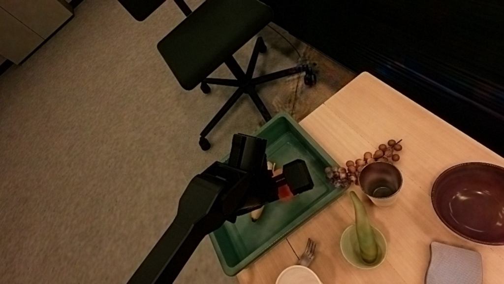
When you look at this picture and think about how far things are from the camera, which would you say is nearer, the green toy chilli located at (370, 250) or the metal utensil located at (305, 263)?
The green toy chilli.
Who's farther from the camera here, the office chair located at (223, 26) or the cup located at (385, 194)?
The office chair.
How wide is the cup located at (385, 194), for grasping purposes? Roughly is fine.
3 in.
Depth estimate for the grapes located at (353, 171), please. Roughly is fine.
22 in.
